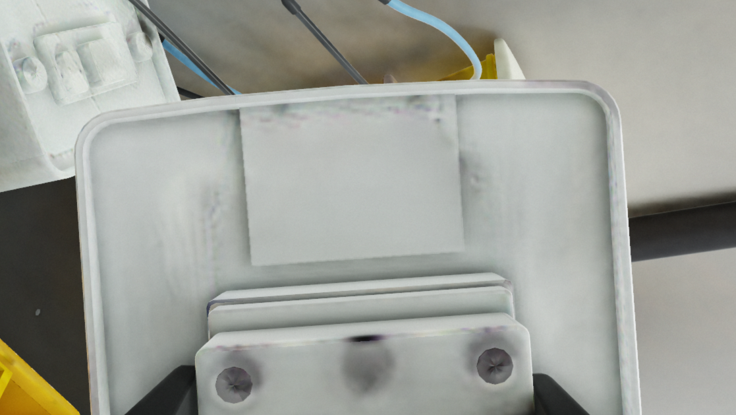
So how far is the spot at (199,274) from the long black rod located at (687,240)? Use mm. 436 mm
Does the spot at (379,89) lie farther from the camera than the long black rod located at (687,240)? no
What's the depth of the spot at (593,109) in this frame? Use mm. 129 mm
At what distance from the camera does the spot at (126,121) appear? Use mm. 129 mm
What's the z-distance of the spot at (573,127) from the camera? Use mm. 130 mm
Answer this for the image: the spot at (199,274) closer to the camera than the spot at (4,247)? yes
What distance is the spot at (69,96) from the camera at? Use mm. 262 mm
